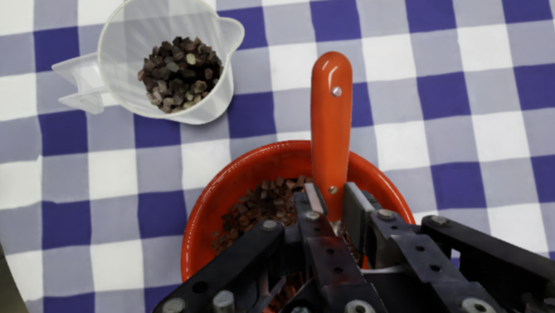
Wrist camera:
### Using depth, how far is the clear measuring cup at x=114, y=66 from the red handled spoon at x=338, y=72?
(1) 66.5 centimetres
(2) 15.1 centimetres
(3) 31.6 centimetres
(2)

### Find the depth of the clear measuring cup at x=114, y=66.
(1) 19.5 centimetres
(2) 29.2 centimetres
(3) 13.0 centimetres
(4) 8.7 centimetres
(1)

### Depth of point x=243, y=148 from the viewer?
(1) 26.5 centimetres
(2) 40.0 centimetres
(1)

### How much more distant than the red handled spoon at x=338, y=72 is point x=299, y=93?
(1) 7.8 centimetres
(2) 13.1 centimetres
(2)

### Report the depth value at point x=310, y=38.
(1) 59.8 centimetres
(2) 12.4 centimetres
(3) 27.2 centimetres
(3)

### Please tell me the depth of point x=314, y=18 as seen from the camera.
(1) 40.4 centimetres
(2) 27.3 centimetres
(2)

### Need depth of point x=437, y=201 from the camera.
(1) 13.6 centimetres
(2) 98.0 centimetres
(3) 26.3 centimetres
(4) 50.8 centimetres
(3)

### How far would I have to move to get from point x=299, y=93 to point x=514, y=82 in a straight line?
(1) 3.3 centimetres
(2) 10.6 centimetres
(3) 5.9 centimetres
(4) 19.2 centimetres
(4)

